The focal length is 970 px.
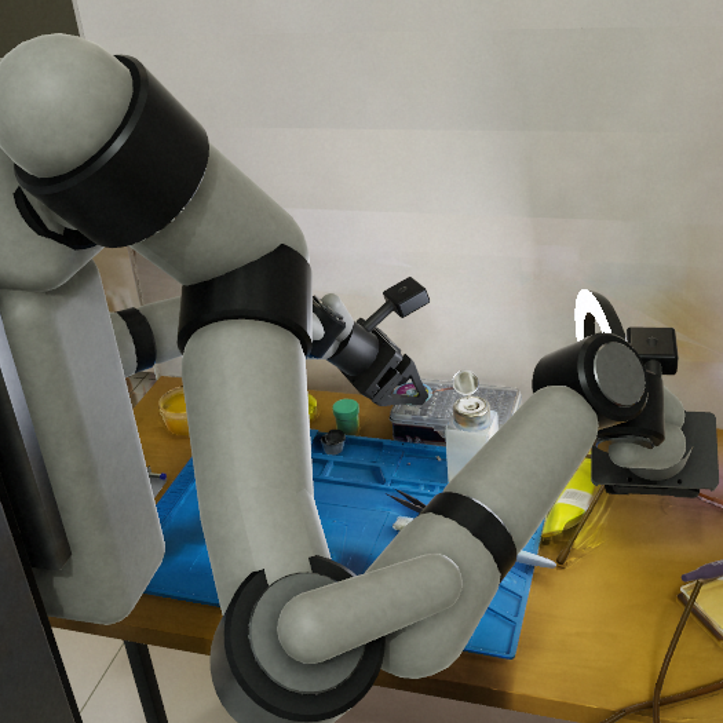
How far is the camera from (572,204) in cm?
114.2

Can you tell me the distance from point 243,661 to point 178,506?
0.695 meters

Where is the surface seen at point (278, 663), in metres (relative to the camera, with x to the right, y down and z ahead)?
(-0.043, 0.155, 0.511)

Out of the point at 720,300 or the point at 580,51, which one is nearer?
the point at 580,51

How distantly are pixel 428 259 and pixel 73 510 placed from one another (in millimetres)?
663

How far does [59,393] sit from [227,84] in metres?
0.658

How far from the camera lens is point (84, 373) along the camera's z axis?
0.660 m

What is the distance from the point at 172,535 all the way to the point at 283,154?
0.483m

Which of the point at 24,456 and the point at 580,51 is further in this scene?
the point at 580,51

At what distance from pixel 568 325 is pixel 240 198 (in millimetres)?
717

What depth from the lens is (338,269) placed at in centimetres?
128.4

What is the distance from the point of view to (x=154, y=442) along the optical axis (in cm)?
131.6

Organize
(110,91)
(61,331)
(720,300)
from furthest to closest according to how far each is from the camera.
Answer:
(720,300) > (61,331) > (110,91)

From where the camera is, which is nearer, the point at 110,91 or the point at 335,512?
the point at 110,91

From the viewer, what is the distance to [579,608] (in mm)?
1003

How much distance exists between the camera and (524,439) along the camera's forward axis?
62.8cm

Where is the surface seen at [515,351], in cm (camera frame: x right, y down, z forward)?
(20.1, -1.3, 127.2)

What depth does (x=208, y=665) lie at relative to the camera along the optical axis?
193.3cm

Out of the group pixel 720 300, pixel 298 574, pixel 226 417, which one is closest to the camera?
pixel 298 574

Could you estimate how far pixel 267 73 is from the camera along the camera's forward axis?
3.823ft

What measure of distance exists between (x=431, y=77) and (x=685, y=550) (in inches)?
23.45

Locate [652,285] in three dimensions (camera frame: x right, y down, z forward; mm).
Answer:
(350, -91, 1167)

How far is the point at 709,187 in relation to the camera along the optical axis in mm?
1085
